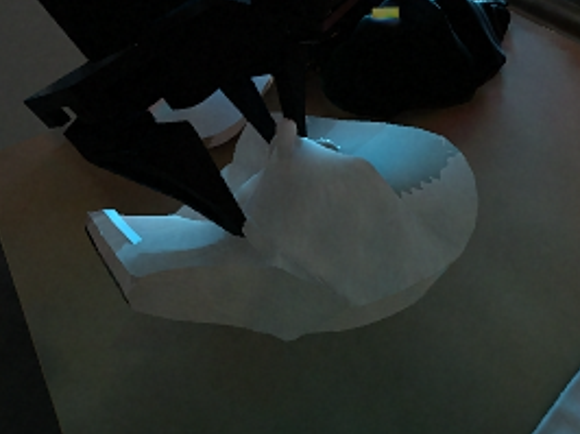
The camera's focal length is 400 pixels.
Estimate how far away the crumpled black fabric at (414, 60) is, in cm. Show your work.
True size ≈ 19.5 cm
Endpoints: (349, 113), (452, 30)
Size in pixels = √((452 − 349)² + (113 − 30)²) = 132 px
Depth = focal length × true size ÷ size in pixels = 400 × 19.5 ÷ 132 = 59.1 cm
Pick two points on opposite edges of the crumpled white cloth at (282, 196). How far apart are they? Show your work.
True size ≈ 10.5 cm
Endpoints: (270, 333), (290, 120)
Size in pixels = √((290 − 270)² + (333 − 120)²) = 214 px
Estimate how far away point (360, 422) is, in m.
0.333
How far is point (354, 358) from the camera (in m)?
0.365
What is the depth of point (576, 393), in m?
0.347
